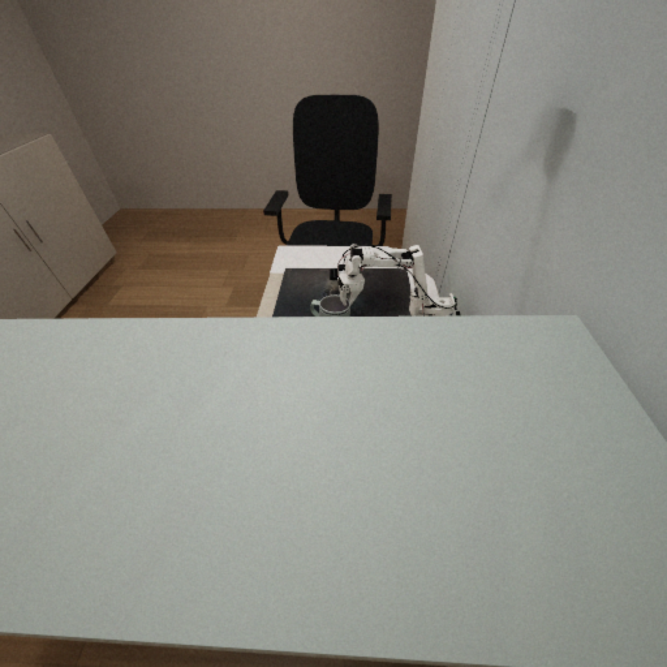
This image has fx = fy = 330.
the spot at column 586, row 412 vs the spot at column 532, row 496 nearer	the spot at column 532, row 496
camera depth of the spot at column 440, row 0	149.0 cm
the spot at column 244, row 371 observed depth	49.0 cm
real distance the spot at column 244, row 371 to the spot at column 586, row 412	46.5 cm
